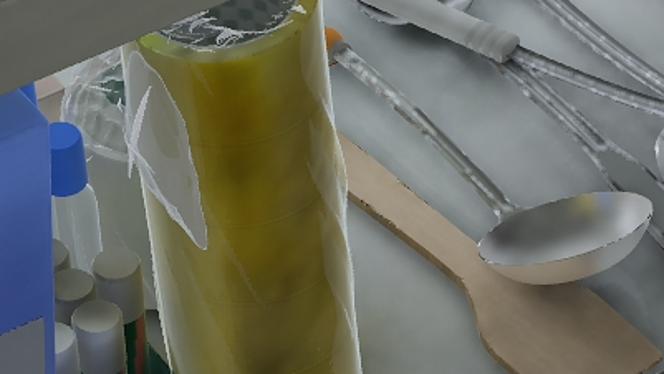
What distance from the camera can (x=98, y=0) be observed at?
1736 millimetres

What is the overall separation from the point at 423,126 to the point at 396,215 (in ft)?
0.189

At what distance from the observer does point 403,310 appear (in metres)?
2.164

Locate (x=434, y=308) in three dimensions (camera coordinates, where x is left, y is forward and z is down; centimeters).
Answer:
(-5.4, 216.4, 6.4)

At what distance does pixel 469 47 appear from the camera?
228.9cm

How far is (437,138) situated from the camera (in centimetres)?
222.9

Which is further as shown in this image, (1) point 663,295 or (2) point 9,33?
(1) point 663,295

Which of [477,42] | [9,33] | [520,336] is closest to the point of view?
[9,33]

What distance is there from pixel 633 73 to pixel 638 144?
0.155 ft

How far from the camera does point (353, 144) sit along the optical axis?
2250 millimetres

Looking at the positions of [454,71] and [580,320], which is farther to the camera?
[454,71]

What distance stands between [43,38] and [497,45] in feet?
1.926

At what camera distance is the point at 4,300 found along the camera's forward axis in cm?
185.4

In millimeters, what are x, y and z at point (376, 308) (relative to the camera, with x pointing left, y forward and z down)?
(-24, 2165, 64)

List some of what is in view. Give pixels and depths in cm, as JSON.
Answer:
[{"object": "large ladle", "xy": [575, 249], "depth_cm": 217.9}, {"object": "beige wooden spatula", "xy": [563, 320], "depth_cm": 214.4}]

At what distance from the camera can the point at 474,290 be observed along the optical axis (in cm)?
216.1

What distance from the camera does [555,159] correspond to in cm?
224.6

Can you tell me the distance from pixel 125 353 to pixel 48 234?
21.0 centimetres
